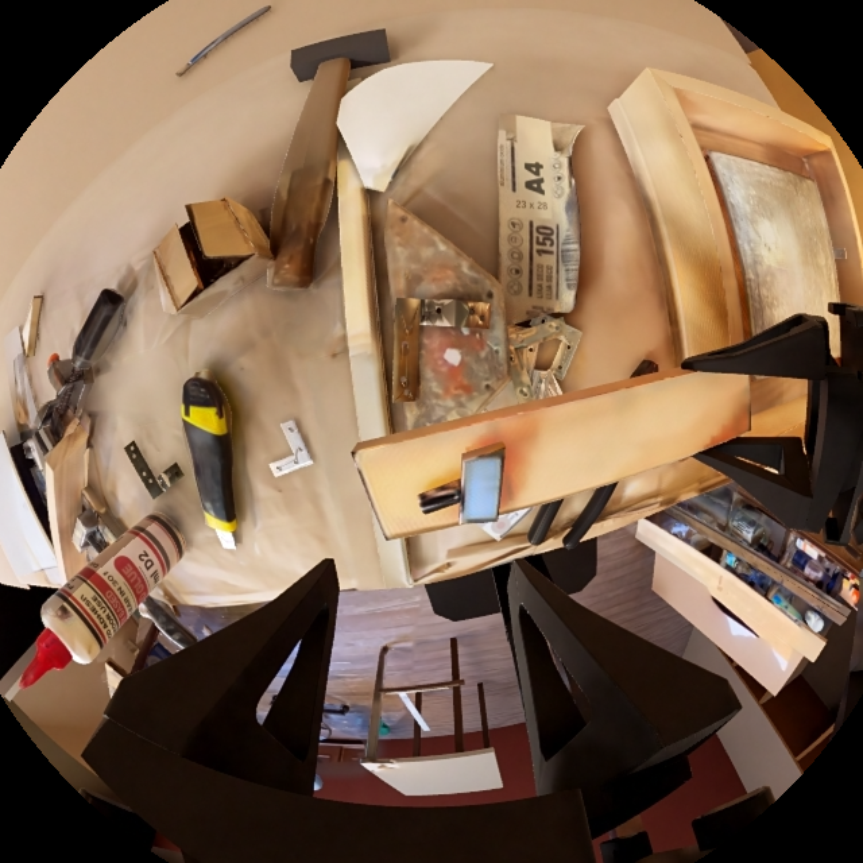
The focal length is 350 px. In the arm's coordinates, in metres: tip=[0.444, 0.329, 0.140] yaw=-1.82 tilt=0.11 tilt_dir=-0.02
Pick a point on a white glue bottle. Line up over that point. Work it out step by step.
White glue bottle: pixel (131, 557)
Going straight down, the gripper lands at: (426, 511)
Offset right in the picture ≈ -0.269 m
Offset up in the picture ≈ -0.102 m
Picture right, in the arm's axes = (cos(yaw), sin(yaw)) = (cos(-1.82), sin(-1.82)) = (-0.247, -0.969)
Picture up, in the arm's axes = (-sin(yaw), cos(yaw)) = (0.969, -0.247)
Move = offset right * picture right + offset up * picture up = -0.269 * (-0.247, -0.969) + (-0.102) * (0.969, -0.247) = (-0.032, 0.286) m
New position = tip + move = (0.444, 0.329) + (-0.032, 0.286) = (0.412, 0.615) m
Length of the move = sqrt((-0.032)^2 + 0.286^2) = 0.288 m
Lined up already (within 0.02 m)? 0.288 >= 0.02, so no
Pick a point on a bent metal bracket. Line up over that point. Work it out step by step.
Bent metal bracket: pixel (402, 359)
Going straight down, the gripper lands at: (426, 511)
Offset right in the picture ≈ -0.016 m
Offset up in the picture ≈ 0.057 m
Picture right, in the arm's axes = (cos(yaw), sin(yaw)) = (cos(-1.82), sin(-1.82)) = (-0.247, -0.969)
Picture up, in the arm's axes = (-sin(yaw), cos(yaw)) = (0.969, -0.247)
Move = offset right * picture right + offset up * picture up = -0.016 * (-0.247, -0.969) + 0.057 * (0.969, -0.247) = (0.059, 0.001) m
New position = tip + move = (0.444, 0.329) + (0.059, 0.001) = (0.503, 0.330) m
Length of the move = sqrt(0.059^2 + 0.001^2) = 0.059 m
Lined up already (within 0.02 m)? 0.059 >= 0.02, so no
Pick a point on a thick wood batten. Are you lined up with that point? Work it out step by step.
Thick wood batten: pixel (393, 465)
Going straight down, the gripper lands at: (426, 511)
Offset right in the picture ≈ -0.014 m
Offset up in the picture ≈ 0.017 m
Picture right, in the arm's axes = (cos(yaw), sin(yaw)) = (cos(-1.82), sin(-1.82)) = (-0.247, -0.969)
Picture up, in the arm's axes = (-sin(yaw), cos(yaw)) = (0.969, -0.247)
Move = offset right * picture right + offset up * picture up = -0.014 * (-0.247, -0.969) + 0.017 * (0.969, -0.247) = (0.020, 0.009) m
New position = tip + move = (0.444, 0.329) + (0.020, 0.009) = (0.464, 0.338) m
Length of the move = sqrt(0.020^2 + 0.009^2) = 0.022 m
Lined up (within 0.02 m)? 0.022 >= 0.02, so no
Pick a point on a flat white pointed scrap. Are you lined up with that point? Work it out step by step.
Flat white pointed scrap: pixel (401, 97)
Going straight down, the gripper lands at: (426, 511)
Offset right in the picture ≈ -0.025 m
Offset up in the picture ≈ 0.269 m
Picture right, in the arm's axes = (cos(yaw), sin(yaw)) = (cos(-1.82), sin(-1.82)) = (-0.247, -0.969)
Picture up, in the arm's axes = (-sin(yaw), cos(yaw)) = (0.969, -0.247)
Move = offset right * picture right + offset up * picture up = -0.025 * (-0.247, -0.969) + 0.269 * (0.969, -0.247) = (0.267, -0.042) m
New position = tip + move = (0.444, 0.329) + (0.267, -0.042) = (0.711, 0.287) m
Length of the move = sqrt(0.267^2 + (-0.042)^2) = 0.270 m
Lined up (within 0.02 m)? 0.270 >= 0.02, so no
